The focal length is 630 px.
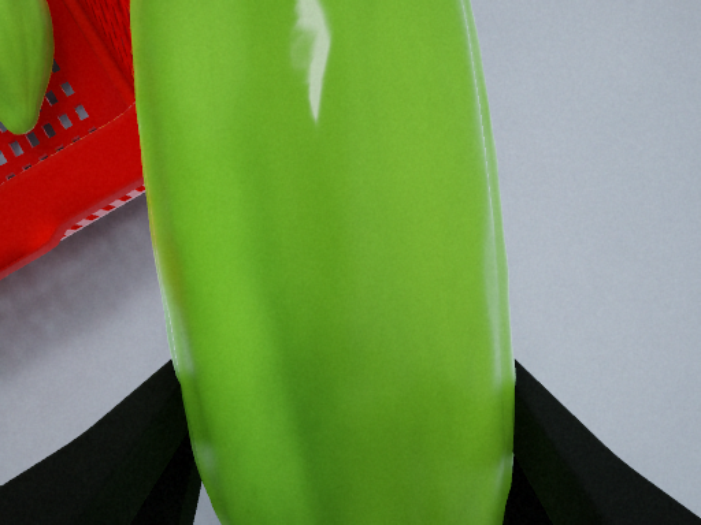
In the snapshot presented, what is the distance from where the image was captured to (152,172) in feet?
0.26

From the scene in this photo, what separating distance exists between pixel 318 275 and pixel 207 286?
0.01 meters

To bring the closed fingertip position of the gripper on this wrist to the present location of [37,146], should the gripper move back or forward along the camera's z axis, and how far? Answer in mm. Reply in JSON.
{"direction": "forward", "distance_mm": 143}

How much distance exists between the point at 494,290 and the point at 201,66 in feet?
0.15

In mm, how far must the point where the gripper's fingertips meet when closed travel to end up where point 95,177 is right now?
82

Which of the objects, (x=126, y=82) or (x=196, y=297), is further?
(x=126, y=82)

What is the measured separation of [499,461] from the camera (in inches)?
3.43

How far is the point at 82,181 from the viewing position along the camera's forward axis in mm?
149

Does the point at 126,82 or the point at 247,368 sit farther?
the point at 126,82

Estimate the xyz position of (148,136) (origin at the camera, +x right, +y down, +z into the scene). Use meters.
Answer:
(-0.025, -0.016, 0.079)

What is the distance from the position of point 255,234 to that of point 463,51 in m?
0.04

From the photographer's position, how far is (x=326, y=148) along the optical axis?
0.228 ft

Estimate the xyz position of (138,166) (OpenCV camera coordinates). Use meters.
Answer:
(-0.050, -0.023, 0.150)

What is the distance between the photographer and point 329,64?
0.227 ft

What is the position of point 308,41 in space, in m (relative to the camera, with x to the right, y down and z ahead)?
(-0.005, -0.024, 0.069)

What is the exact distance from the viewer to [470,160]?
7.9 centimetres

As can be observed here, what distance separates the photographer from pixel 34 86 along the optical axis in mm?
229

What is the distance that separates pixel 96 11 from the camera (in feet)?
0.79

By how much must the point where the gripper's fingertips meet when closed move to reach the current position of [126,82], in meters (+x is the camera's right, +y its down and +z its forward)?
(-0.091, -0.093, 0.145)

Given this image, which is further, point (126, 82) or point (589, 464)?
point (126, 82)

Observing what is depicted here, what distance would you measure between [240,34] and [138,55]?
17 mm

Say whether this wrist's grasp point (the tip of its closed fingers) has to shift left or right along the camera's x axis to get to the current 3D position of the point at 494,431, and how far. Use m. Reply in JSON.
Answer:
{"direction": "right", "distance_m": 0.020}

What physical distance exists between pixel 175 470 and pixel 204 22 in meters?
0.07

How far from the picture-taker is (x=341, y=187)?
0.07 m

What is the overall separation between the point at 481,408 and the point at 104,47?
23.8 centimetres
